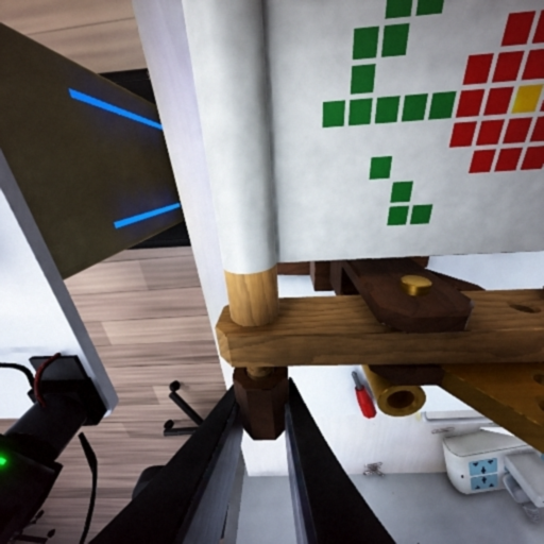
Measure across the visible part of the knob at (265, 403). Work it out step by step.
Actual size ~ 1.7 cm
Endpoints: (239, 403), (285, 403)
Size in pixels = 285 - 239 = 46 px
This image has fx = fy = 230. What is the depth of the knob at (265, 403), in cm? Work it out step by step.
Distance from the camera = focal length * actual size / size in pixels = 230 * 1.7 / 46 = 8.5 cm
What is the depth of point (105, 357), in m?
1.314
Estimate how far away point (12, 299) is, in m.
0.262
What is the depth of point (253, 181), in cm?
5.4
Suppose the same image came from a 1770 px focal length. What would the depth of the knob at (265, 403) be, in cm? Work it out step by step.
Distance from the camera = focal length * actual size / size in pixels = 1770 * 1.7 / 46 = 65.4 cm
